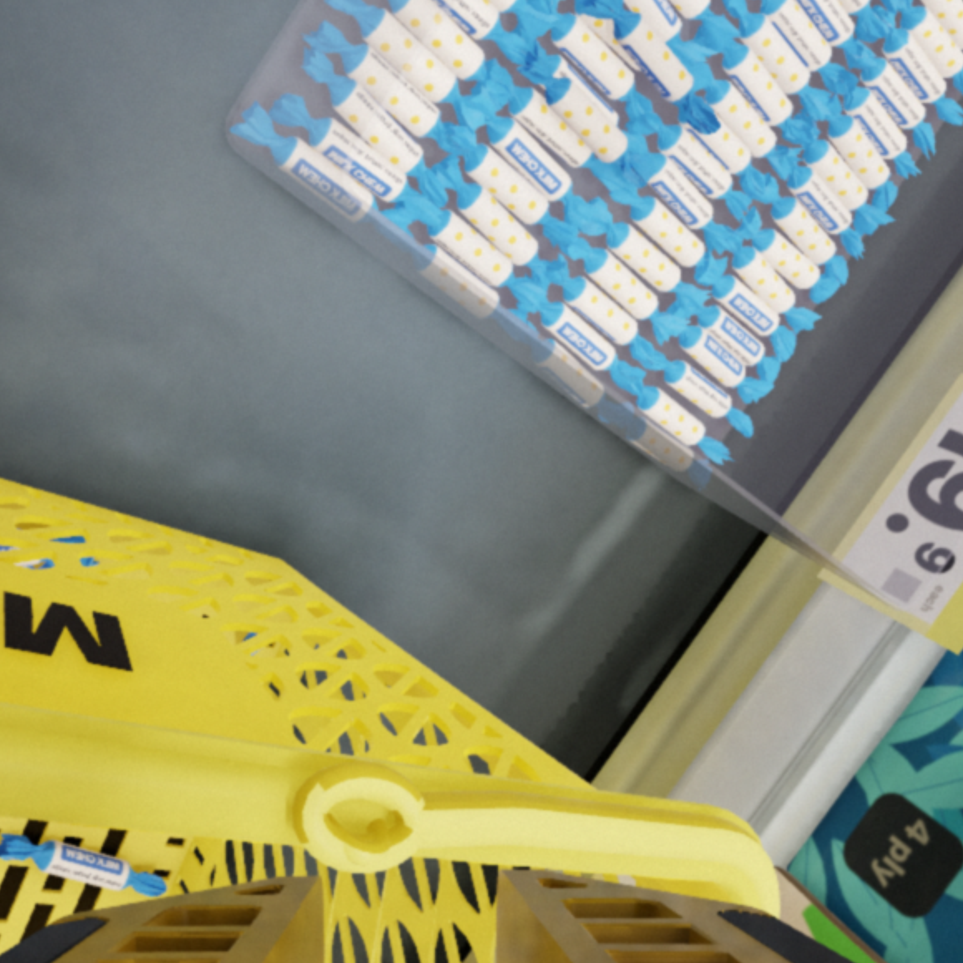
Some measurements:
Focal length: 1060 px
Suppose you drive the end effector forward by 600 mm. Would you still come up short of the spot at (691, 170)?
no
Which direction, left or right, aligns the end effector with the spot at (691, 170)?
right
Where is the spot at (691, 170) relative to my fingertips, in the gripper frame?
115 mm right, then 127 mm up, then 317 mm forward
